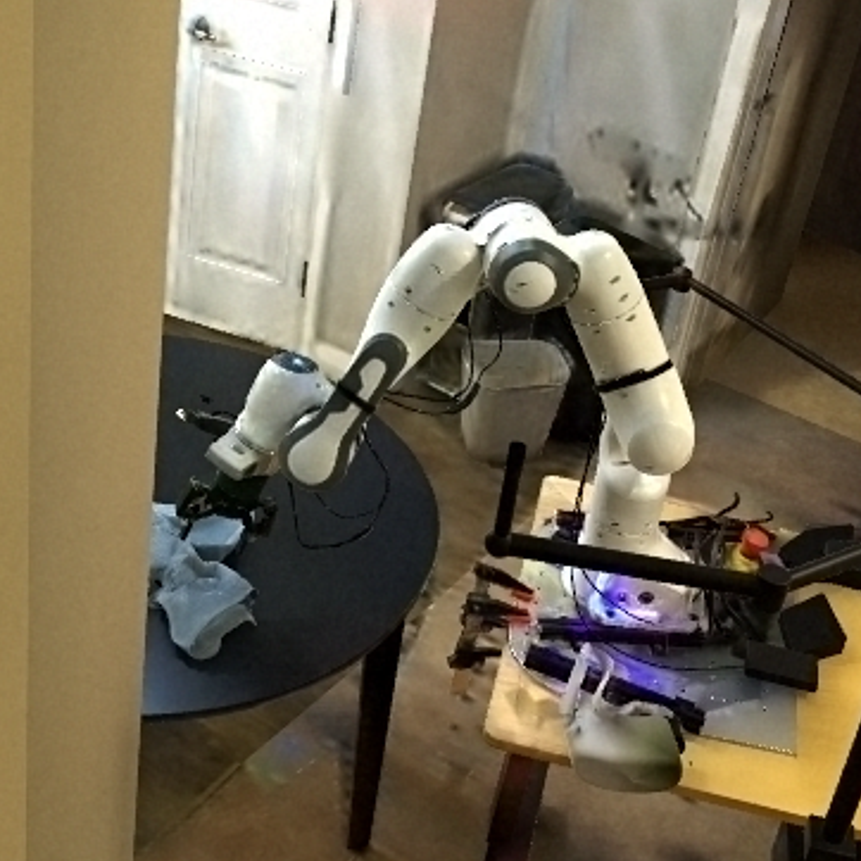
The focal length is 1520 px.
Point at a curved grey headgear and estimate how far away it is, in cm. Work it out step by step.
Location: (636, 762)
Opposite edges: (564, 690), (672, 787)
Size in the image = √((672 − 564)² + (787 − 690)²) = 145 px
Actual size ≈ 19.3 cm
Depth = focal length × actual size / size in the image = 1520 × 19.3 / 145 = 202.3 cm
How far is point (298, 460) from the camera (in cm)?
212.7
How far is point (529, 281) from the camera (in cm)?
201.9
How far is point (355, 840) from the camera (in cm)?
291.9
